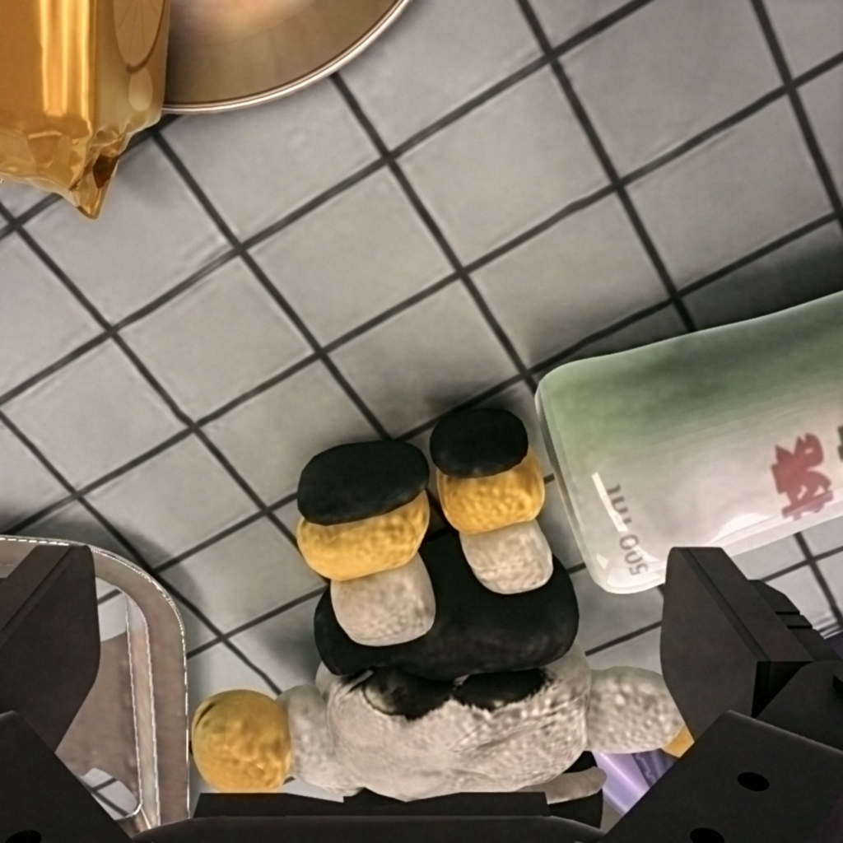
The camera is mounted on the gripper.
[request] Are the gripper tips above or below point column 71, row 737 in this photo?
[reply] Above.
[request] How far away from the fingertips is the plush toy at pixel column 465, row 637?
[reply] 0.121 m.
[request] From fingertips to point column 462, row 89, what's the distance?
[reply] 0.134 m.
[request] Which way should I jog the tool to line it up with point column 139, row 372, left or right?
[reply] Left.
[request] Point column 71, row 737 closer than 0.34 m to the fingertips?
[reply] Yes.
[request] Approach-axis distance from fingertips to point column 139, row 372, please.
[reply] 0.133 m.
